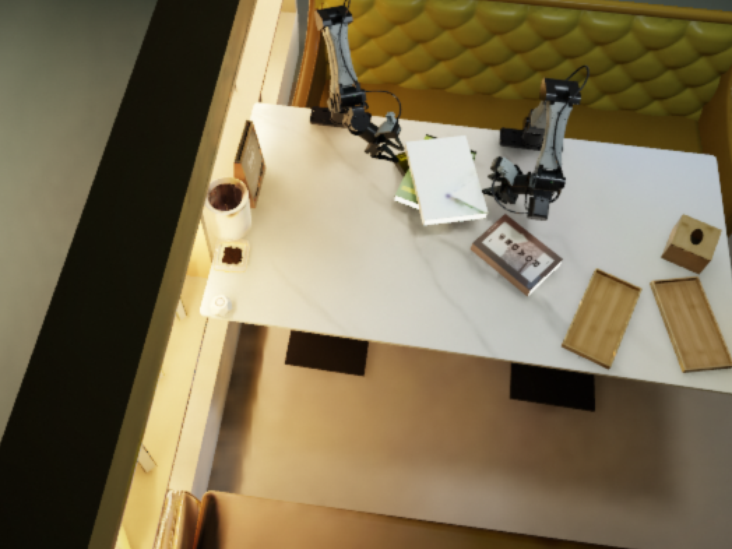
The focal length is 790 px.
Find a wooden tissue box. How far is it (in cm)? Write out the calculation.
Pixel: (687, 236)
Edge pixels: (682, 266), (701, 222)
Size in pixels = √((701 - 682)² + (266 - 222)²) = 48 px
True size ≈ 13.8 cm
Distance from the camera = focal length · true size / size in pixels = 790 · 13.8 / 48 = 227.1 cm
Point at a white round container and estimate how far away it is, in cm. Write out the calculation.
Pixel: (233, 203)
Edge pixels: (227, 177), (227, 238)
Size in pixels = 238 - 177 = 61 px
True size ≈ 18.4 cm
Distance from the camera = focal length · true size / size in pixels = 790 · 18.4 / 61 = 238.3 cm
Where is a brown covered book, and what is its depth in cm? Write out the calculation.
Pixel: (523, 259)
Edge pixels: (487, 230), (546, 278)
Size in pixels = √((546 - 487)² + (278 - 230)²) = 76 px
True size ≈ 21.8 cm
Distance from the camera = focal length · true size / size in pixels = 790 · 21.8 / 76 = 226.6 cm
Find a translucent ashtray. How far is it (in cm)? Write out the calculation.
Pixel: (225, 249)
Edge pixels: (228, 272), (233, 238)
Size in pixels = √((233 - 228)² + (272 - 238)²) = 34 px
True size ≈ 10.6 cm
Distance from the camera = focal length · true size / size in pixels = 790 · 10.6 / 34 = 246.3 cm
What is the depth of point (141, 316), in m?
1.811
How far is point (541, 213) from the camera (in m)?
2.201
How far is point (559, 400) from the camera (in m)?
2.860
